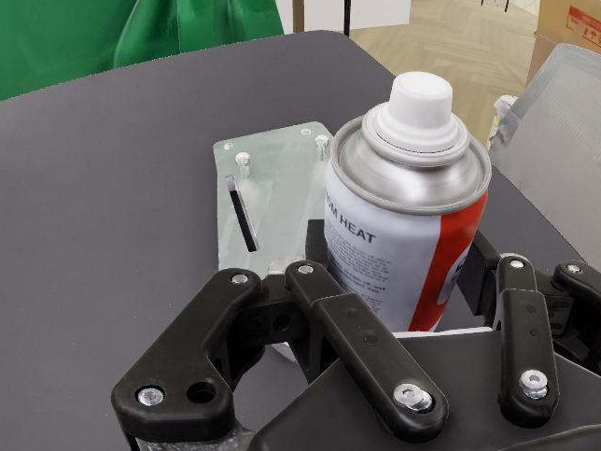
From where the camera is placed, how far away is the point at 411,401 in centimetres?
7.1

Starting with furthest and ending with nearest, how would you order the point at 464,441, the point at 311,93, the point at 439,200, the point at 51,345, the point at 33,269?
the point at 311,93 → the point at 33,269 → the point at 51,345 → the point at 439,200 → the point at 464,441

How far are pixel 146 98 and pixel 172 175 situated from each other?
0.623 ft

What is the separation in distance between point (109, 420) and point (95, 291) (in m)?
0.12

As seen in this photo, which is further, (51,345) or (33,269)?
(33,269)

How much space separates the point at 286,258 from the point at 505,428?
0.09m

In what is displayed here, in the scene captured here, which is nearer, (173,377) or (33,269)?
(173,377)

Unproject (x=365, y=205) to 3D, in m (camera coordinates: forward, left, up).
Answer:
(0.118, -0.018, 0.005)

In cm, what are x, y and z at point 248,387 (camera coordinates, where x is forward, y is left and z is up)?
(29.1, 3.6, -11.5)

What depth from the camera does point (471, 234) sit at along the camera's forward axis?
0.413 feet

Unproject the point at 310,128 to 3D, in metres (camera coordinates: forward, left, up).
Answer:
(0.469, -0.011, 0.107)

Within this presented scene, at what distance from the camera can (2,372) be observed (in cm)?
28.4

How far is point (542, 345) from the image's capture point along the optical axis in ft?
0.27

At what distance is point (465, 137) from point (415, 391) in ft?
0.24

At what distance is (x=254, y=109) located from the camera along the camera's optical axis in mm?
537

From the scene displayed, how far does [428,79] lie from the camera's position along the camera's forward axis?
11.2 cm

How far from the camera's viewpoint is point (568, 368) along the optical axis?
8.1 centimetres

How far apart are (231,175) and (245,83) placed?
22.8cm

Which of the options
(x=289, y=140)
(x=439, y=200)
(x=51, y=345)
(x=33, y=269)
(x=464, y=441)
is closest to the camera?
(x=464, y=441)

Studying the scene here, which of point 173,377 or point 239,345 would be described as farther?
point 239,345

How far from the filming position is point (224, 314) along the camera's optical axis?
0.10m

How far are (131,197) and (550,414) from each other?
0.43 meters

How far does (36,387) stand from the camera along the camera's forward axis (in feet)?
0.92
